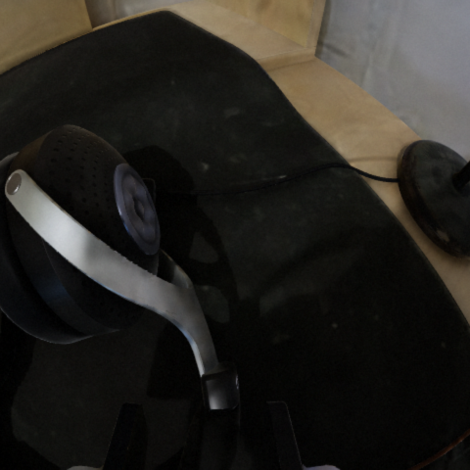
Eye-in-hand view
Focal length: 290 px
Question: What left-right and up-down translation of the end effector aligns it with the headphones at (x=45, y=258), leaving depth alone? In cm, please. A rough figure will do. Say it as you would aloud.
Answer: left five centimetres, up six centimetres

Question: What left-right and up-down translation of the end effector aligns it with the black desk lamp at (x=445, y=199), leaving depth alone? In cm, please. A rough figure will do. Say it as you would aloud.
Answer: right nineteen centimetres, up seven centimetres

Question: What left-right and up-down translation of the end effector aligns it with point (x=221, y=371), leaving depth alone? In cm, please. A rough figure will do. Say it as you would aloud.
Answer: right one centimetre, up two centimetres

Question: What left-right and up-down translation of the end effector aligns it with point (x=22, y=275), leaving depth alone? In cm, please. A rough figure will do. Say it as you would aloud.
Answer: left six centimetres, up five centimetres

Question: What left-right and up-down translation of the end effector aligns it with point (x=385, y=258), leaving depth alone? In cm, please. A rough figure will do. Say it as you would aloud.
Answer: right twelve centimetres, up two centimetres

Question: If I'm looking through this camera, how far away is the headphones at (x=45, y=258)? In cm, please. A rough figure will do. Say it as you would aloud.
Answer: eight centimetres

